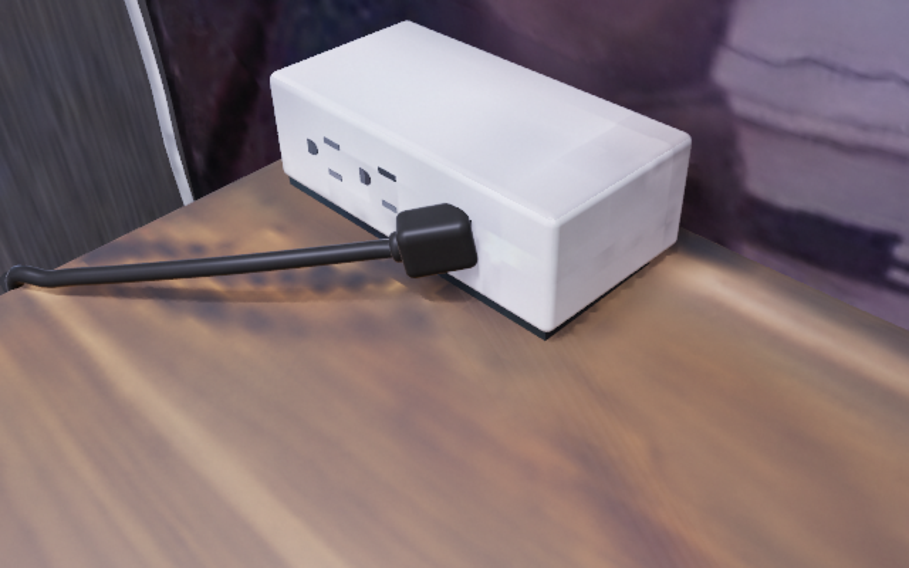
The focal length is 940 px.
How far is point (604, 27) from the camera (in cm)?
31.8
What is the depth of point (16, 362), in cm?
30.0
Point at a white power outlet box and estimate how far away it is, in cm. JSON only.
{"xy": [570, 164], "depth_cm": 29.0}
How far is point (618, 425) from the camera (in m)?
0.269
